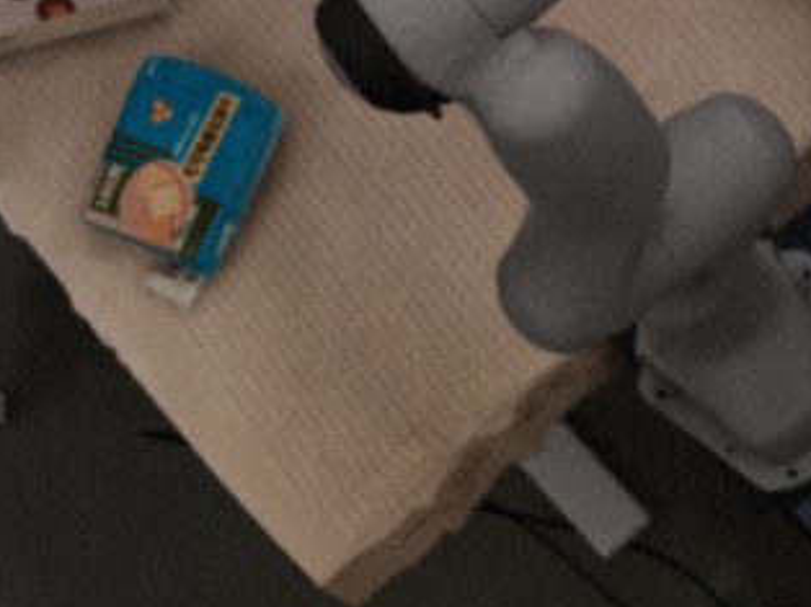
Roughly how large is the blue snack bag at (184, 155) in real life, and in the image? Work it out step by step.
Actual size ≈ 17.8 cm
Edges: (143, 247), (221, 74)
Apparent size = √((221 - 143)² + (247 - 74)²) = 190 px
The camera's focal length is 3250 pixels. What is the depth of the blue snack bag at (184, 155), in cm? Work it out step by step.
Depth = focal length · actual size / apparent size = 3250 · 17.8 / 190 = 304.5 cm
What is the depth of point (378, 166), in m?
3.001
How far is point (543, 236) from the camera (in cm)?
244.9
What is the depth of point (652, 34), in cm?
292.9
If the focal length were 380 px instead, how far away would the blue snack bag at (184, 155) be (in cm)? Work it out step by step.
Depth = focal length · actual size / apparent size = 380 · 17.8 / 190 = 35.6 cm
